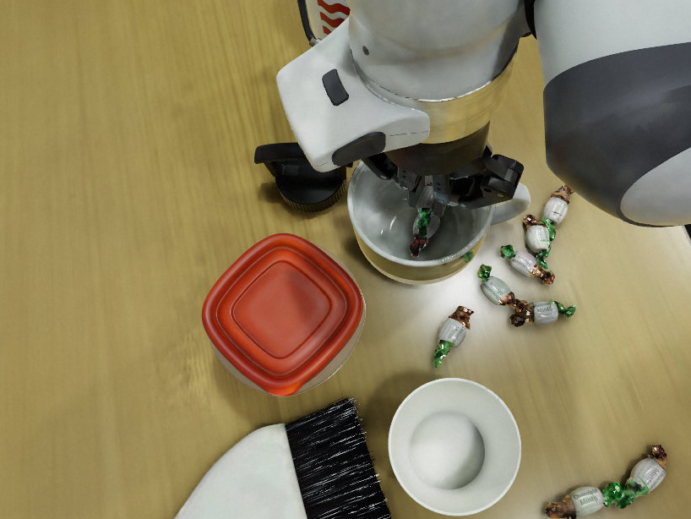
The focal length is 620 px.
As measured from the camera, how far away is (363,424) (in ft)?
1.77

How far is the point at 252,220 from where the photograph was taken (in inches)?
24.11

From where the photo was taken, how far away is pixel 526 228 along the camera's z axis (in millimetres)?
570

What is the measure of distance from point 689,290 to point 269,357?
14.53 inches

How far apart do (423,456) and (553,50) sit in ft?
1.20

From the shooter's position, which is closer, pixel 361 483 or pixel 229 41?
pixel 361 483

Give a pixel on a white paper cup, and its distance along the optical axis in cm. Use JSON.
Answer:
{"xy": [463, 439], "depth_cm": 51.3}

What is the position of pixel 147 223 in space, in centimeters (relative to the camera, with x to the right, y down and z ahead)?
(-19.8, -3.6, 62.3)

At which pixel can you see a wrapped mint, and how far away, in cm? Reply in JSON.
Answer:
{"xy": [422, 207], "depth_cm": 52.6}

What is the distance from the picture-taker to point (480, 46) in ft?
0.92

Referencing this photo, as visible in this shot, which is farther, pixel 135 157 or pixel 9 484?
pixel 135 157

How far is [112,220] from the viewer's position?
629 mm

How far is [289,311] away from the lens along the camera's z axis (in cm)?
49.4

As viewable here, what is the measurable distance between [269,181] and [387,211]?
12.5cm

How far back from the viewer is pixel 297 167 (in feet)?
1.97

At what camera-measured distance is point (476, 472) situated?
0.51 meters

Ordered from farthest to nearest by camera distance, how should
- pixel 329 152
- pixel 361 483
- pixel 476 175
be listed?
pixel 361 483
pixel 476 175
pixel 329 152

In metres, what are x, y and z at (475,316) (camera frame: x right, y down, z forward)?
(0.116, 0.051, 0.558)

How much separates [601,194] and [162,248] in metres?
0.47
